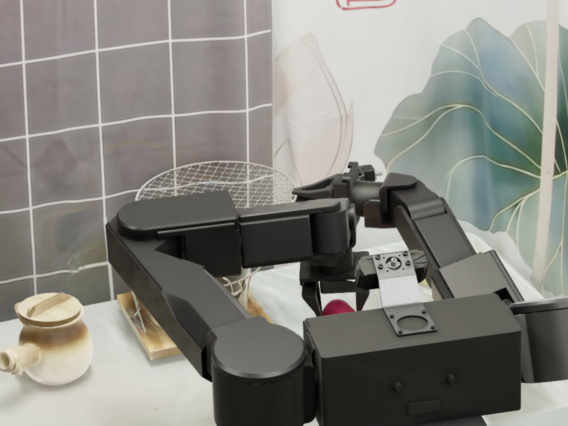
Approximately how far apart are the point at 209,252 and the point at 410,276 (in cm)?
33.2

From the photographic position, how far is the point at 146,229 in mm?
2842

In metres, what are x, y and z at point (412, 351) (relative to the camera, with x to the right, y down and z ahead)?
(0.160, 0.174, 2.582)

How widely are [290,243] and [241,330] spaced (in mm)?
306

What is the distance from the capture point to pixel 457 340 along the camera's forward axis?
2589 mm

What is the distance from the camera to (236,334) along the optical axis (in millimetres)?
2621

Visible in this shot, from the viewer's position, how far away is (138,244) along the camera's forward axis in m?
2.843

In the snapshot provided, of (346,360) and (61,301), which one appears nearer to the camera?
(346,360)

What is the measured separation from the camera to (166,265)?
9.166 ft

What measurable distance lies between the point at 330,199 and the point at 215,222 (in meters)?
0.185

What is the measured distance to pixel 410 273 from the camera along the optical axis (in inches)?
105.64

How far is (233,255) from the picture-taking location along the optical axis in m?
2.885

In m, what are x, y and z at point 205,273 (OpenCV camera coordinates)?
(-0.105, 0.081, 2.776)

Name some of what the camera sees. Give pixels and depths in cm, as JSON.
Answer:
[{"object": "round silver wire grill mesh", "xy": [138, 193], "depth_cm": 331.9}]

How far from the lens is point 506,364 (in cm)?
261.9

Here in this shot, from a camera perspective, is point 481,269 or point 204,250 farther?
point 481,269

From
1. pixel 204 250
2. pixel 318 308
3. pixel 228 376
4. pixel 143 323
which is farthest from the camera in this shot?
pixel 143 323

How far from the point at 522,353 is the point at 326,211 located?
40.5cm
